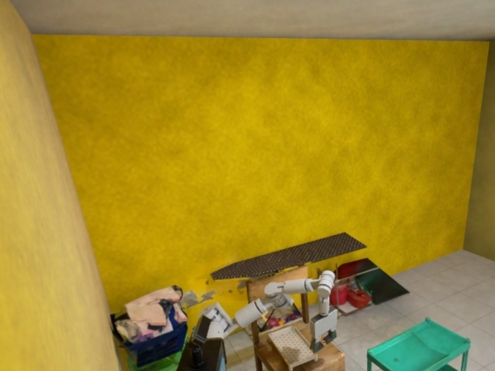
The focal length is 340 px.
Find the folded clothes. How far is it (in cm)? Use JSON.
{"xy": [139, 325], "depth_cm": 229.2}
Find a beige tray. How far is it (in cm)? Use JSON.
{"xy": [290, 342], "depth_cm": 217.9}
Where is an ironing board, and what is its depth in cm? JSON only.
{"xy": [250, 270], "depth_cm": 294.1}
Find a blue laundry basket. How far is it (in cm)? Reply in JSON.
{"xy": [140, 359], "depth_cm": 229.7}
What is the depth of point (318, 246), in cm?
331.2
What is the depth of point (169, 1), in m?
1.609
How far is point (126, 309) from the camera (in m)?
2.401
